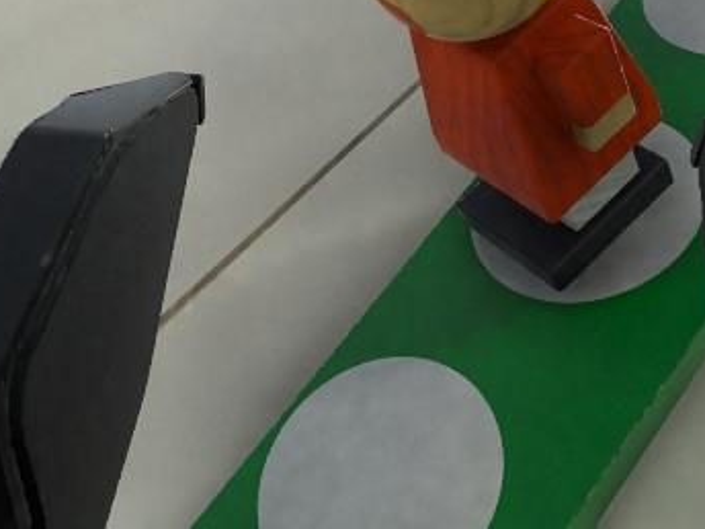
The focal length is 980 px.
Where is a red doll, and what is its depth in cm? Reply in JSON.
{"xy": [525, 29], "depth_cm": 14.2}
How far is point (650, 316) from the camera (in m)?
0.160
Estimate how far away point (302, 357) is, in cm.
19.6
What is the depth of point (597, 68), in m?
0.141
